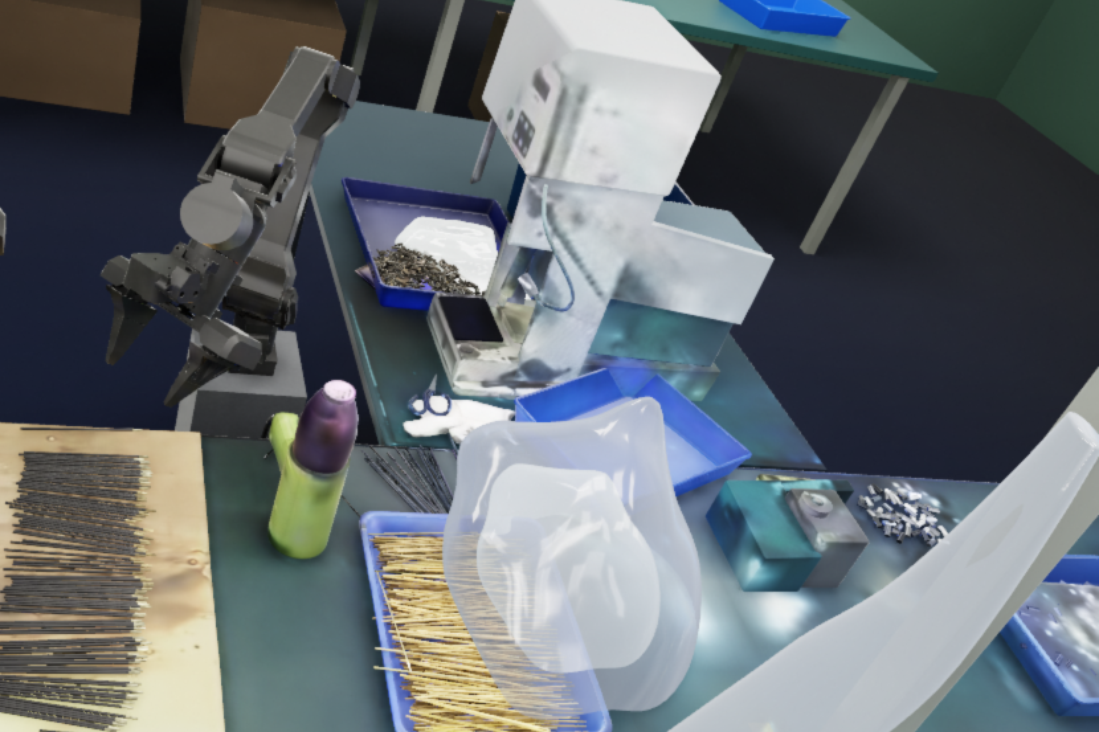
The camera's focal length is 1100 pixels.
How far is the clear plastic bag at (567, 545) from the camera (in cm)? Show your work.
Real size: about 29.7 cm
Endpoints: (548, 422), (594, 711)
Apparent size = sqrt((594 - 548)^2 + (711 - 422)^2) = 293 px
Distance from the camera = focal length * real size / apparent size = 1100 * 29.7 / 293 = 111.5 cm
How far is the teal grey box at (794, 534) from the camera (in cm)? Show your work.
Real size: about 17.7 cm
Endpoints: (715, 536), (865, 534)
Apparent size = sqrt((865 - 715)^2 + (536 - 534)^2) = 150 px
Distance from the camera = focal length * real size / apparent size = 1100 * 17.7 / 150 = 129.8 cm
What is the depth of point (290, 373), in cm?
144.9
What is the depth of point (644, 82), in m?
1.27
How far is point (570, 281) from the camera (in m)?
1.38
